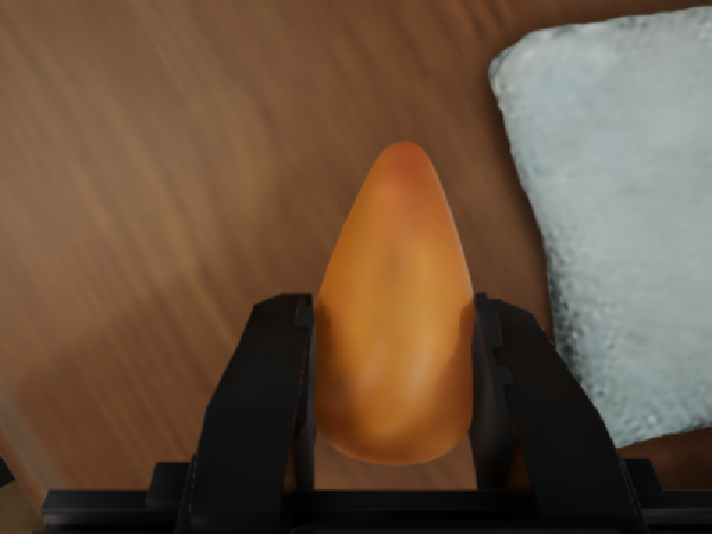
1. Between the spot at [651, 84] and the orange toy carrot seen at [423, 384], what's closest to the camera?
The orange toy carrot seen at [423, 384].
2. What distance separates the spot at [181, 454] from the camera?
0.186 metres.
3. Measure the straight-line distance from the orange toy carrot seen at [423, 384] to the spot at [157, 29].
0.122 metres.
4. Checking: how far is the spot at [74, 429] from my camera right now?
0.186 metres.
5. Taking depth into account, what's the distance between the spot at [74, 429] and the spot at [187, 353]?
0.038 metres.
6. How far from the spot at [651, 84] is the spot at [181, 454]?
0.154 metres.
